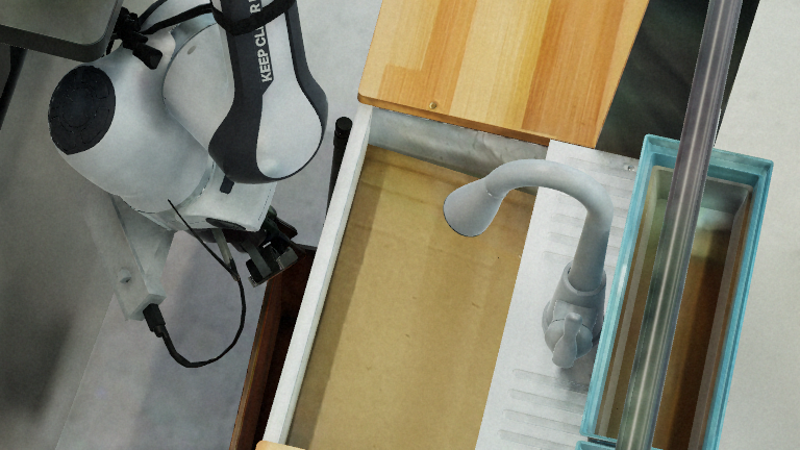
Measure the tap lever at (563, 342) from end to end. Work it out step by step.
Actual size ≈ 3.3 cm
Opposite edges: (550, 350), (588, 330)
Size in pixels = √((588 - 550)² + (350 - 330)²) = 43 px
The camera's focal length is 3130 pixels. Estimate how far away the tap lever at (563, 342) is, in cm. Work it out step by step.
Depth = focal length · actual size / size in pixels = 3130 · 3.3 / 43 = 240.2 cm
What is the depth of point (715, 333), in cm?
231.6
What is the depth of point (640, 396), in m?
1.850
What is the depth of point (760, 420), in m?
3.070
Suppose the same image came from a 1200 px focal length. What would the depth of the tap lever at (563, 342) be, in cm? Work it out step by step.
Depth = focal length · actual size / size in pixels = 1200 · 3.3 / 43 = 92.1 cm
